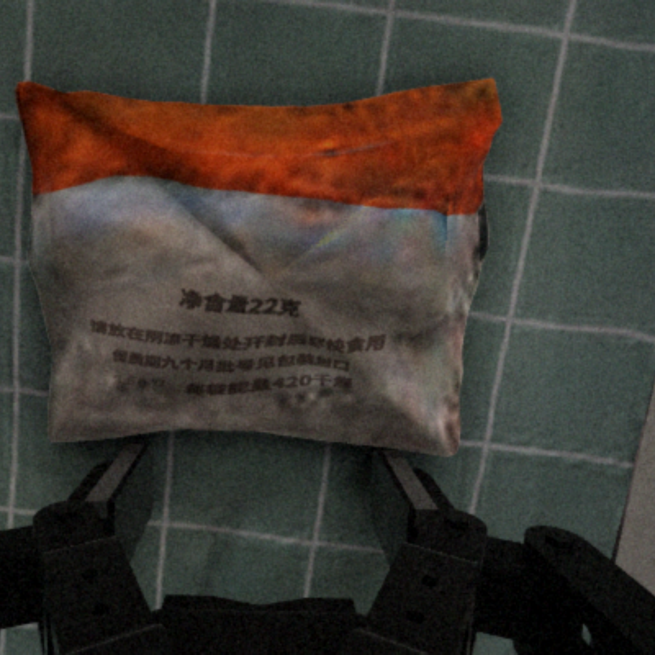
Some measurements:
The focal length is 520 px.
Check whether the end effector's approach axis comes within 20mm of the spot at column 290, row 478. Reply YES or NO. YES
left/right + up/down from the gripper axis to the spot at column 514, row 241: Shift 72mm right and 69mm up.
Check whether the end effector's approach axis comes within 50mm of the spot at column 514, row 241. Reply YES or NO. NO
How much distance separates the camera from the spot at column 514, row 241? Estimated at 147mm.
